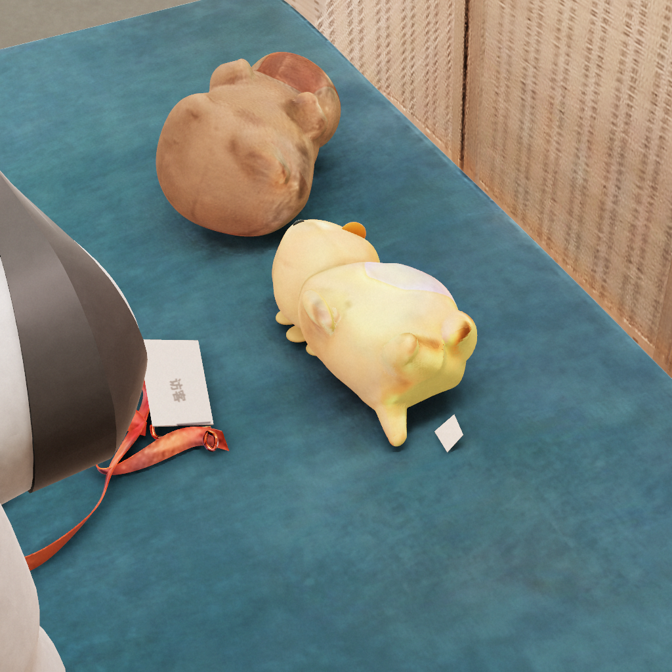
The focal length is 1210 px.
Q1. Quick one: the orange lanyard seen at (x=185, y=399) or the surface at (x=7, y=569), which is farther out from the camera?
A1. The orange lanyard seen at (x=185, y=399)

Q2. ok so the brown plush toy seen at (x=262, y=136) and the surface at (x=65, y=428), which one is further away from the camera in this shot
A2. The brown plush toy seen at (x=262, y=136)

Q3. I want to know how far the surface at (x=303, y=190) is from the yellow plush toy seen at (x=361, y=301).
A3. Approx. 21.4 centimeters

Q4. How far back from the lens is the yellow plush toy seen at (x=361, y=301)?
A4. Approx. 91.5 centimeters

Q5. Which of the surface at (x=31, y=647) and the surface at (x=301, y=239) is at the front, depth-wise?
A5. The surface at (x=31, y=647)

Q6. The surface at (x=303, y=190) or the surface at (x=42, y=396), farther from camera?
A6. The surface at (x=303, y=190)

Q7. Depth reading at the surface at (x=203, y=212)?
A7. Approx. 108.8 centimeters

